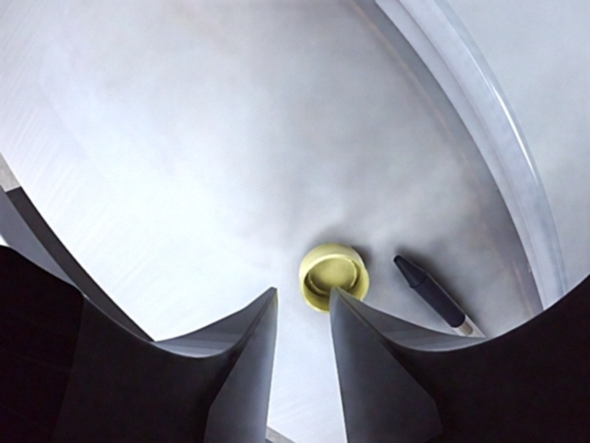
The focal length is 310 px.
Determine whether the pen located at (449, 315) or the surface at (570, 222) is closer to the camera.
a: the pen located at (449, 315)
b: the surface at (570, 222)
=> b
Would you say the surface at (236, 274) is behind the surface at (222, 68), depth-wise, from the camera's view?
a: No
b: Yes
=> b
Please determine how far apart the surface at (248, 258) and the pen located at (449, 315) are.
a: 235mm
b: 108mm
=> b
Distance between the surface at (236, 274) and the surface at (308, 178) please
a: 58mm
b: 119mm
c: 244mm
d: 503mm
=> a
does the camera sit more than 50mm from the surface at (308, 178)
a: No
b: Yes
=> b
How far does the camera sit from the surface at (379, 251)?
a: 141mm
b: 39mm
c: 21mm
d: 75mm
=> a
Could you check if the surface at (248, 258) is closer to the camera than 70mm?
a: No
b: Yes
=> a
